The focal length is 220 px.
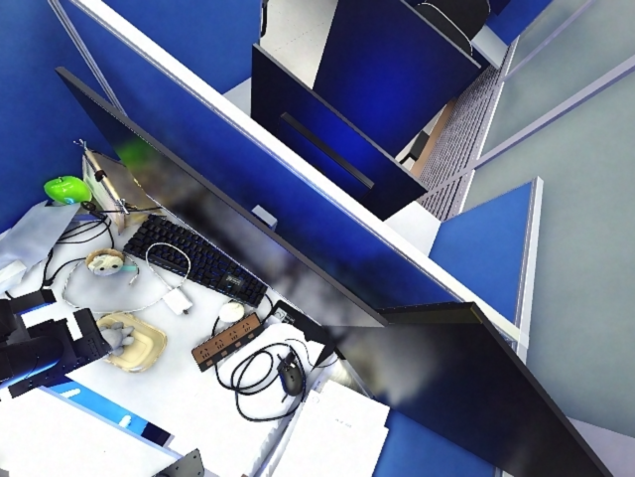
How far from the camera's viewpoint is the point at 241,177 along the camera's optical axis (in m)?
0.615

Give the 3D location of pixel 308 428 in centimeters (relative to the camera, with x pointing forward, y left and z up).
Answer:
(60.6, 1.4, -51.5)

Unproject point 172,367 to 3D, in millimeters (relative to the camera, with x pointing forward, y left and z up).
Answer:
(671, 399, -364)

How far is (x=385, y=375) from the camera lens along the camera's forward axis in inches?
22.11

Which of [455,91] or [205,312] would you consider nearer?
[455,91]

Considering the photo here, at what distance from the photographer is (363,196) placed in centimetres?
67.7

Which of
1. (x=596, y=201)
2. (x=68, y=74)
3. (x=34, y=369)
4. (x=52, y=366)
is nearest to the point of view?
(x=68, y=74)

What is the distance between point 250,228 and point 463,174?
4.923 ft

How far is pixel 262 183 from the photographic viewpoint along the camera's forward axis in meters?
0.576

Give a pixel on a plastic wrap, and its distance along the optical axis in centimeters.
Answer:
[36, 238], 63.5 centimeters

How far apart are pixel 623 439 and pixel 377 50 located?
95.4 cm

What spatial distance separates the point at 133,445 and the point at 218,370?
0.231 m

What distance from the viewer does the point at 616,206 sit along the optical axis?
19.72 inches

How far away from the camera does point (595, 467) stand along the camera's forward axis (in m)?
0.219

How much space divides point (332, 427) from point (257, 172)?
0.721m

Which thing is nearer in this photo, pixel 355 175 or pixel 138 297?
pixel 355 175

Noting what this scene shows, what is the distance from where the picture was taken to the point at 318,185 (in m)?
0.454

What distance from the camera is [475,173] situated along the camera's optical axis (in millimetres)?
1251

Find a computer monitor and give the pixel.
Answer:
(262, 259)
